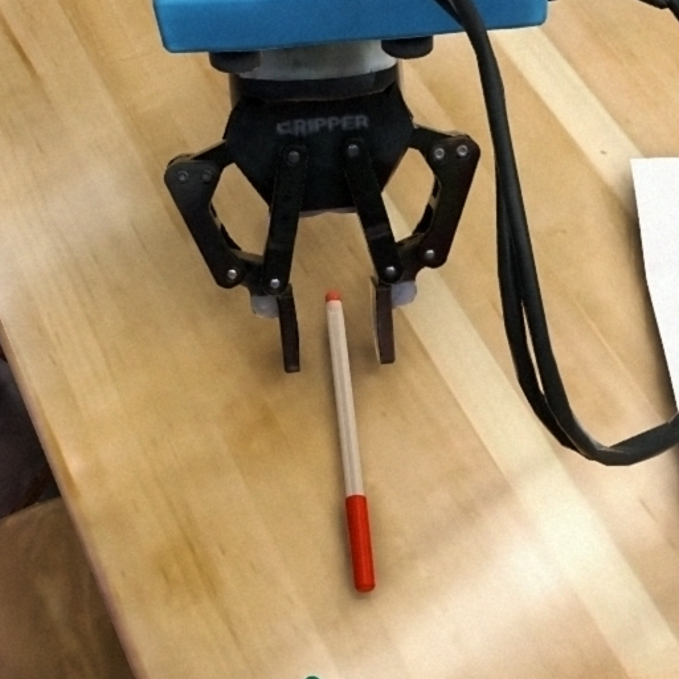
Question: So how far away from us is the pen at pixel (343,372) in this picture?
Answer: Somewhere near 55.1 centimetres.

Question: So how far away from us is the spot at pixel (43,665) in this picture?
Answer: Somewhere near 81.4 centimetres.

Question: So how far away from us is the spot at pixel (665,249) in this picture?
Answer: Somewhere near 58.1 centimetres.

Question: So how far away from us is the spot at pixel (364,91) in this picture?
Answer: Somewhere near 48.2 centimetres.

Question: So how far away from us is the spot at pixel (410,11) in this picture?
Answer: Somewhere near 40.6 centimetres.

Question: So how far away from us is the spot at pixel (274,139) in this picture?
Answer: Somewhere near 50.4 centimetres.

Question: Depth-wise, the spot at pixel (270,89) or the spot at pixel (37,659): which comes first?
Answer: The spot at pixel (270,89).

